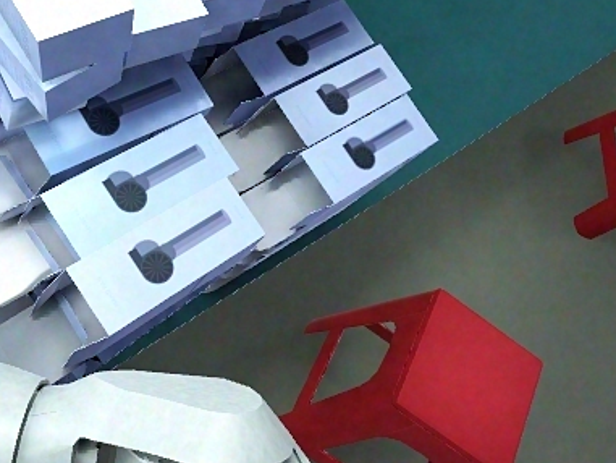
Between the stacked box at pixel (361,157) and the spot at (55,169), the one lying at greater depth is the stacked box at pixel (361,157).
The depth of the spot at (459,15) minus the depth of the spot at (283,76) comes out to 55.4 centimeters.
The vector from the spot at (144,117) to the stacked box at pixel (361,157) has a length of 28.3 centimeters.
The estimated depth of the spot at (329,182) from the camera is 94.1 centimeters.
